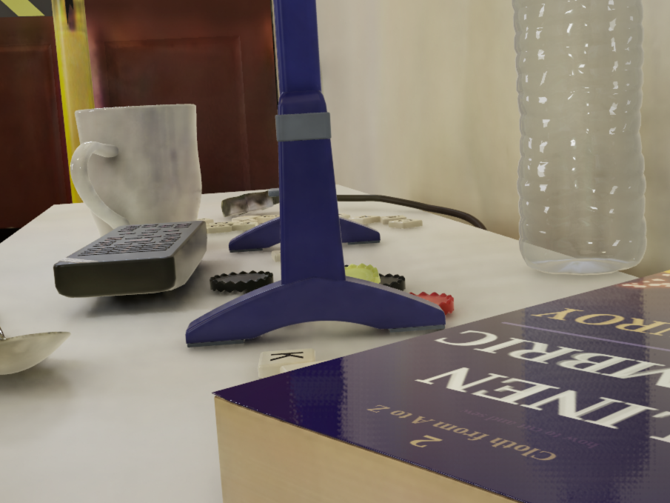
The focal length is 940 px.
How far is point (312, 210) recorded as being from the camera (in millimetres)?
357

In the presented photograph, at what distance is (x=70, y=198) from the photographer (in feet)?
6.805

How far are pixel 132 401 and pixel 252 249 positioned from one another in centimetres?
32.9

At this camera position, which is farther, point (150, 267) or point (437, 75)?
point (437, 75)

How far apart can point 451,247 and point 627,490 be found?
1.492 feet

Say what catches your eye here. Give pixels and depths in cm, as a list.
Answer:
- silver spoon [3,353]: 30.4 cm
- blue game board [312,275]: 35.9 cm
- dark cord [403,203]: 82.4 cm
- clear water bottle [598,93]: 43.8 cm
- black remote control [178,252]: 44.8 cm
- black chip [240,284]: 47.1 cm

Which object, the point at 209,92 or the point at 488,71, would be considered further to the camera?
the point at 209,92

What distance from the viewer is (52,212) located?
3.390 feet

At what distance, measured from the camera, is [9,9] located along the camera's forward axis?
1.872 metres

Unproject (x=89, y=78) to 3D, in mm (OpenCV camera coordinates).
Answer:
(-491, -346, 1893)

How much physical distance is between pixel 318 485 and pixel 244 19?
199.4 centimetres

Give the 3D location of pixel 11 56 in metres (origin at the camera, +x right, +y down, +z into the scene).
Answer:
(-0.693, -0.417, 2.028)

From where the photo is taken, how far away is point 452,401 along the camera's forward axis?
18.0 cm

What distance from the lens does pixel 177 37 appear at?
2.060m

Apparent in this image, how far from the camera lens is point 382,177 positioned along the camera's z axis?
4.638 feet

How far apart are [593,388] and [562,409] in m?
0.014

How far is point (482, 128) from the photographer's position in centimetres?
88.0
